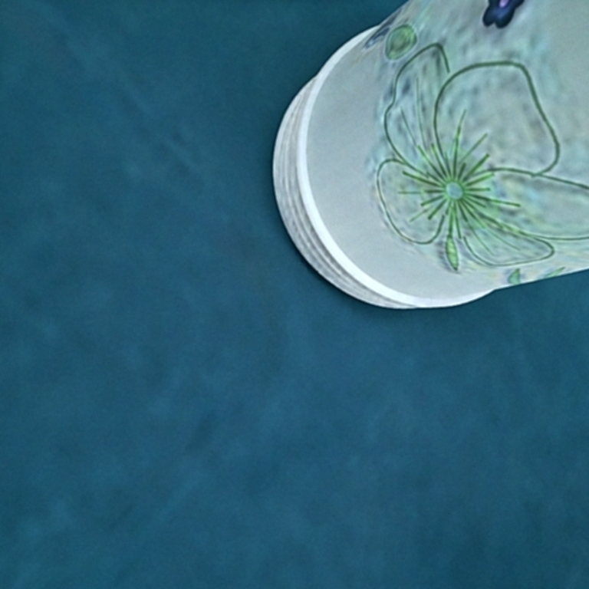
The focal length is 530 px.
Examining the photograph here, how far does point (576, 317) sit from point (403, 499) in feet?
0.272

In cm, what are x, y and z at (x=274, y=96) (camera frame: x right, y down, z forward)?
(-0.5, -5.4, 14.4)

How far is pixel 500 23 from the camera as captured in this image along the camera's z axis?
0.219 feet

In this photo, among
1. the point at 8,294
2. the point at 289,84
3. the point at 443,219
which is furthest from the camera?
the point at 289,84

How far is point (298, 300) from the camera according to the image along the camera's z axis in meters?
0.145

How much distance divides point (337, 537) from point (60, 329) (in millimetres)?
92

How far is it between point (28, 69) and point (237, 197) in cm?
5.8

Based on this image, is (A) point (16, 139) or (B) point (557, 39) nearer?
(B) point (557, 39)

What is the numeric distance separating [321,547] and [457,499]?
44mm

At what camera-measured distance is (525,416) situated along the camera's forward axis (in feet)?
0.544

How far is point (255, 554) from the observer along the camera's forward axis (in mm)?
139

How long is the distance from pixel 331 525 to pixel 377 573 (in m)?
0.021

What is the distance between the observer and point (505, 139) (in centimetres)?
7.1

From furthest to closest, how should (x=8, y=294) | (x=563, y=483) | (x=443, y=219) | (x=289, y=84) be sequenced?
(x=563, y=483)
(x=289, y=84)
(x=8, y=294)
(x=443, y=219)

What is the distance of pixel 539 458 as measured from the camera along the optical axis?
167 millimetres

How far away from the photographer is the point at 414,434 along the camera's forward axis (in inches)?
6.06

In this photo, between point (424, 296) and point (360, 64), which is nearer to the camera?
point (360, 64)

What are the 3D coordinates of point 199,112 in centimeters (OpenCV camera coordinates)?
(-2.5, -4.8, 13.8)

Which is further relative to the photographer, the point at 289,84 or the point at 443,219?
the point at 289,84

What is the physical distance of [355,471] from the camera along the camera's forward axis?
0.486 feet

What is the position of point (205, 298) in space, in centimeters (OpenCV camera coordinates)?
(-2.3, 0.1, 13.7)

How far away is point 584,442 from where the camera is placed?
172 mm

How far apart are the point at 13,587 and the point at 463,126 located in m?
0.136
